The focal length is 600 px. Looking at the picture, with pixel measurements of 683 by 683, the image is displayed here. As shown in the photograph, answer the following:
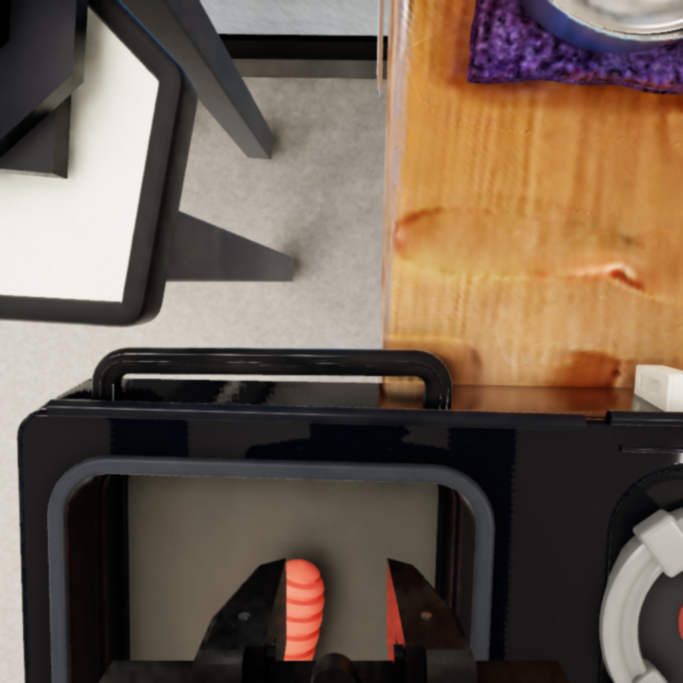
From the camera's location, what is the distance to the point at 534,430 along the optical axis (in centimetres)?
20.1

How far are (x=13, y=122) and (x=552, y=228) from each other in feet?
0.698

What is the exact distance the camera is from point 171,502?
0.798ft

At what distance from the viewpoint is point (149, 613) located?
0.248m

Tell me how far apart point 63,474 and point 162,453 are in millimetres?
35

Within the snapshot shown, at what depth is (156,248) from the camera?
10.22 inches

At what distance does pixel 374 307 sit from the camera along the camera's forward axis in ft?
3.224

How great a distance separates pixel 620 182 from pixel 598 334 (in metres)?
0.060

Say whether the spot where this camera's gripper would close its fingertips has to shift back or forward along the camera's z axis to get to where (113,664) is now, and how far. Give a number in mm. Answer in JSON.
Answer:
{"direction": "back", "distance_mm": 41}

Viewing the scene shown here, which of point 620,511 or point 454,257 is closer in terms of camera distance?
point 620,511

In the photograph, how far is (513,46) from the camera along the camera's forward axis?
8.96 inches

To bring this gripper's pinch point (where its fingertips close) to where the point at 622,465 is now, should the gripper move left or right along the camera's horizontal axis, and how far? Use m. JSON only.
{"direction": "right", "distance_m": 0.095}

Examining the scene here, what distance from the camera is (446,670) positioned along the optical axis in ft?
0.398

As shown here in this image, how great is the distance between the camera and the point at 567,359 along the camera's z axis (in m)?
0.244

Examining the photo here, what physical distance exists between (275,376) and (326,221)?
266mm

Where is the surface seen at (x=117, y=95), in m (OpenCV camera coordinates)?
(-0.094, -0.103, 0.254)

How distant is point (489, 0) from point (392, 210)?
84 mm

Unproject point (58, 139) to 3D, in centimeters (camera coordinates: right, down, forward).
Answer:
(-11.4, -8.2, 24.3)

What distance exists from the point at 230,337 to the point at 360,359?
2.646ft

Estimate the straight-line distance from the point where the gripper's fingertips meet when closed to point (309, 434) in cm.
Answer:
5.3

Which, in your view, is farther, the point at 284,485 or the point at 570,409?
the point at 284,485

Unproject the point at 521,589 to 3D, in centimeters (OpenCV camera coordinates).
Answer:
(6.2, 8.5, 20.6)

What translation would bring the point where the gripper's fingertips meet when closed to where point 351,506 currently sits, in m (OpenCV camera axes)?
(0.005, -0.009, 0.067)

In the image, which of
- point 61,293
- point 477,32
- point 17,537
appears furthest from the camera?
point 17,537

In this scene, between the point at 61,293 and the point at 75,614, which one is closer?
the point at 75,614

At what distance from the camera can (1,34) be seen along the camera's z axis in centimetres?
22.4

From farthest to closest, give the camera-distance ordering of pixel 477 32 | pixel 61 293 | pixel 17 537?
pixel 17 537 > pixel 61 293 > pixel 477 32
